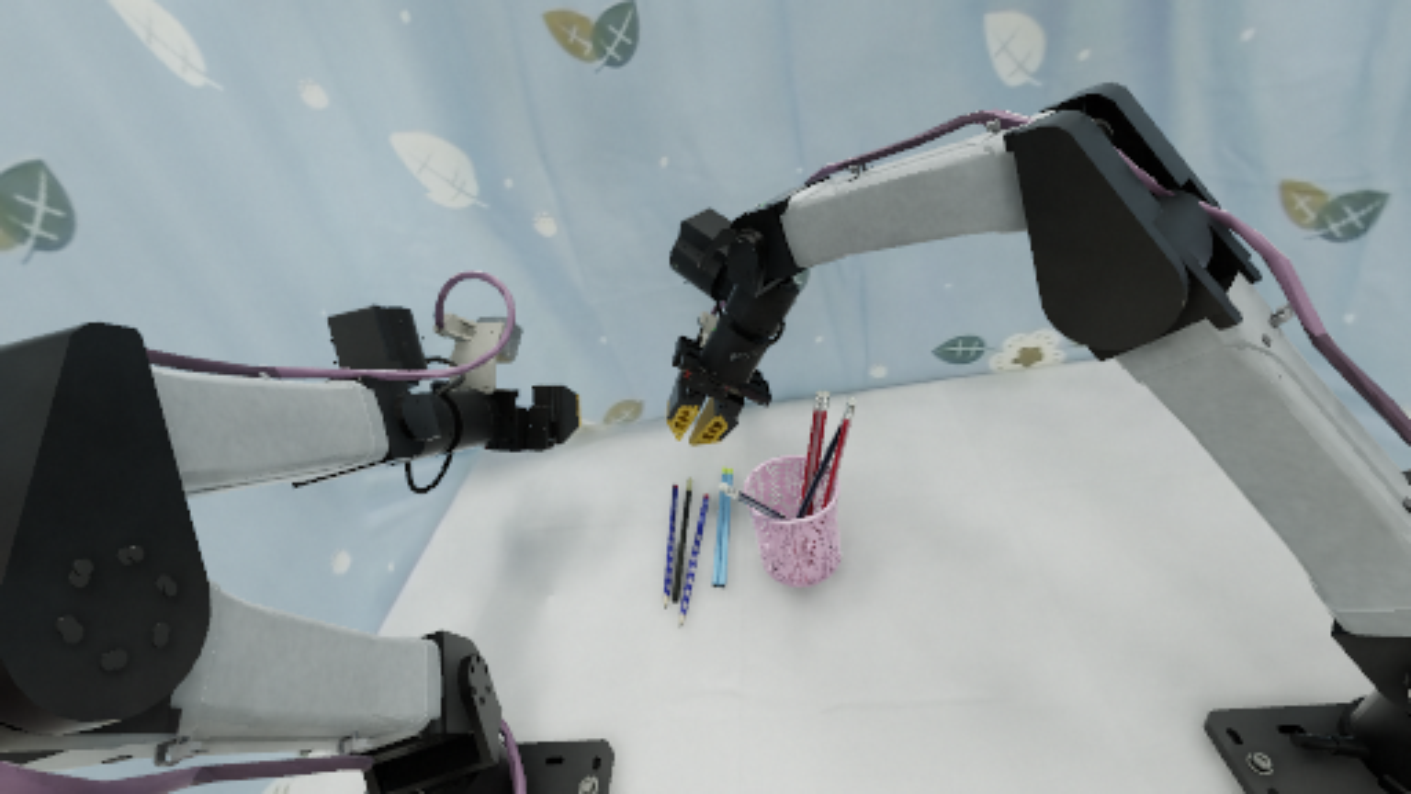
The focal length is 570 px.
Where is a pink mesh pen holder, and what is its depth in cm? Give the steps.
Position in the image: (814, 574)
Edge pixels: (792, 455), (792, 587)
Size in pixels = 587 - 455 = 132 px
True size ~ 12.4 cm
Depth = focal length * true size / size in pixels = 570 * 12.4 / 132 = 53.5 cm
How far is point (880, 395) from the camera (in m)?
0.762
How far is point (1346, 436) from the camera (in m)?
0.282
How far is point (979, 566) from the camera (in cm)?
52.5
